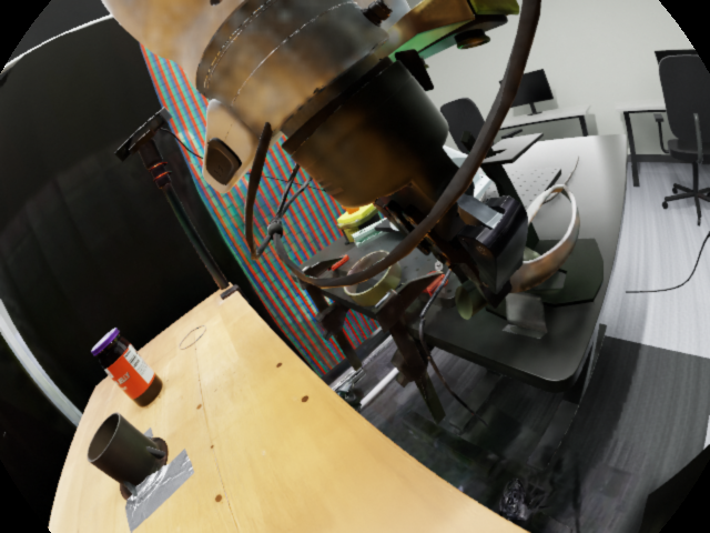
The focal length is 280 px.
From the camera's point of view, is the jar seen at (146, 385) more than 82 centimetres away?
No.

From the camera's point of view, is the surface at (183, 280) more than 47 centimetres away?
Yes.

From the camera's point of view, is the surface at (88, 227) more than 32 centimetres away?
Yes.

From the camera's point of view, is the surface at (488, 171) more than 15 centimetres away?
Yes.

